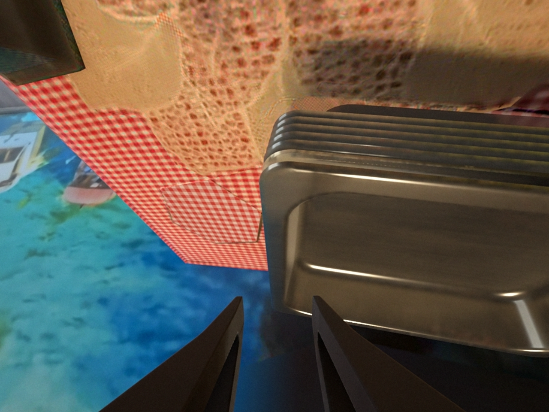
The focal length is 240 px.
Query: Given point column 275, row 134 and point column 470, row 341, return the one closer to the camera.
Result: point column 275, row 134
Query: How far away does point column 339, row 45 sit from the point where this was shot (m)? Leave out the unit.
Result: 0.158
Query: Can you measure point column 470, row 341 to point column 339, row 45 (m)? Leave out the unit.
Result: 0.349
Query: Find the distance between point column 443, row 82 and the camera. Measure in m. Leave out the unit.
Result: 0.164
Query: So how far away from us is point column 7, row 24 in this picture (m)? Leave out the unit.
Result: 0.160
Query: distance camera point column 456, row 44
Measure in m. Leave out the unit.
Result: 0.147
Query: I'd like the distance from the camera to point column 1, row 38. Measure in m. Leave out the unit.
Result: 0.163
